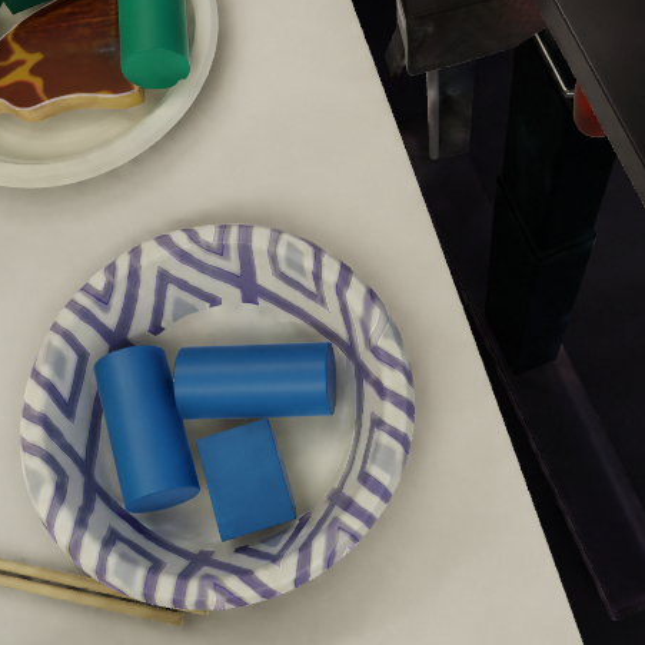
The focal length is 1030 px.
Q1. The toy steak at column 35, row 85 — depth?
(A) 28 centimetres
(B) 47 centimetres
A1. (B) 47 centimetres

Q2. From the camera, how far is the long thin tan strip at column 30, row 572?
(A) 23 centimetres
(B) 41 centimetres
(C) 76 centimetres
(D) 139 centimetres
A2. (B) 41 centimetres

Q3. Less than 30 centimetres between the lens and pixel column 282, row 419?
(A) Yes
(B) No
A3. (B) No

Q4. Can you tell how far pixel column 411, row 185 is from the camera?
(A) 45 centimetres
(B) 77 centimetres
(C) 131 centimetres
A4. (A) 45 centimetres

